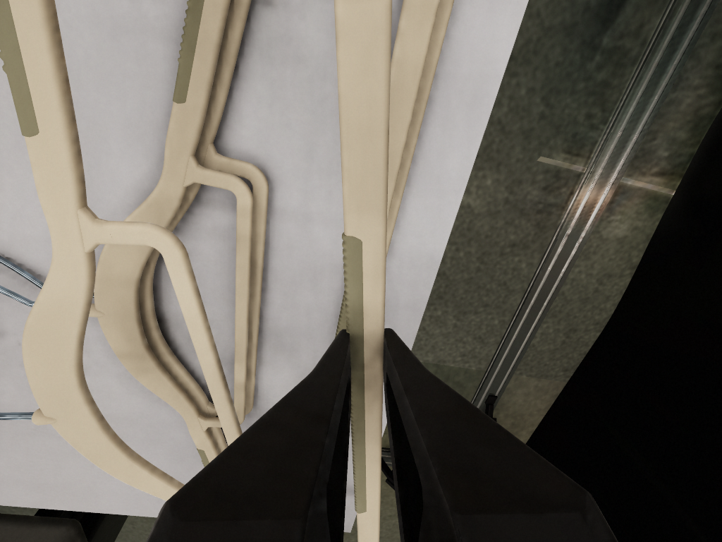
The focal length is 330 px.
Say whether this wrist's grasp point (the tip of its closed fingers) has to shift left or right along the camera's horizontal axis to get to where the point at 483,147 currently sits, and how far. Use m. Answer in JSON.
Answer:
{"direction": "right", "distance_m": 0.274}

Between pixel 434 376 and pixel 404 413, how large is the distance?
0.036ft

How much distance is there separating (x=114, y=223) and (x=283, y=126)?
7.2 centimetres

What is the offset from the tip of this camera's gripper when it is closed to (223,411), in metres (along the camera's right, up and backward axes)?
(-0.054, -0.028, -0.009)

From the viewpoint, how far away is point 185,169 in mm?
130

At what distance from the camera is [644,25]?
651 millimetres

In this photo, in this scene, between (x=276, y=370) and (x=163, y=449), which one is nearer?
(x=276, y=370)

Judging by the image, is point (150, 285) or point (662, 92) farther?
point (662, 92)

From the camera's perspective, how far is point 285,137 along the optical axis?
0.446 ft

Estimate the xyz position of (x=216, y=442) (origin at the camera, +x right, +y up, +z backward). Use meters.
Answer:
(-0.094, -0.112, -0.218)

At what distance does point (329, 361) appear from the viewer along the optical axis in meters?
0.086

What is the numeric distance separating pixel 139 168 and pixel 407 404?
0.144 meters

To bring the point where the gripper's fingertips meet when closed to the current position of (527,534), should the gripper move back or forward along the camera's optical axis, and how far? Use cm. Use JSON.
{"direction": "back", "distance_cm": 7.9}

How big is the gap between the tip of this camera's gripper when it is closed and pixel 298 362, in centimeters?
9.0

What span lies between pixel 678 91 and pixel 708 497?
2.836ft

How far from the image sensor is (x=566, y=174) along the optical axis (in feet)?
2.576

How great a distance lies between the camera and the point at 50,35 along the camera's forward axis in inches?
2.72

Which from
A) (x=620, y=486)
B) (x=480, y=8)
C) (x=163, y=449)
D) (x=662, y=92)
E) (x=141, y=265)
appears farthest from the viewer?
(x=620, y=486)

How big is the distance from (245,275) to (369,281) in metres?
0.079

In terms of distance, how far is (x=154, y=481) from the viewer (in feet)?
0.488

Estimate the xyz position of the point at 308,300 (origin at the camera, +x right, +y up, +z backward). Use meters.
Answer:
(-0.027, -0.016, -0.174)

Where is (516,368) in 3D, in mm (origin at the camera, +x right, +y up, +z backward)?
(489, -307, -1051)

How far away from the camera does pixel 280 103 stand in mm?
130

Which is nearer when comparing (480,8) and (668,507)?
(480,8)

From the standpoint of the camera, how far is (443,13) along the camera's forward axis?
0.114m

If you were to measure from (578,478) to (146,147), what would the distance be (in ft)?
4.478

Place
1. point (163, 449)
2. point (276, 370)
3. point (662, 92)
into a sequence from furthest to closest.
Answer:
point (662, 92) > point (163, 449) > point (276, 370)
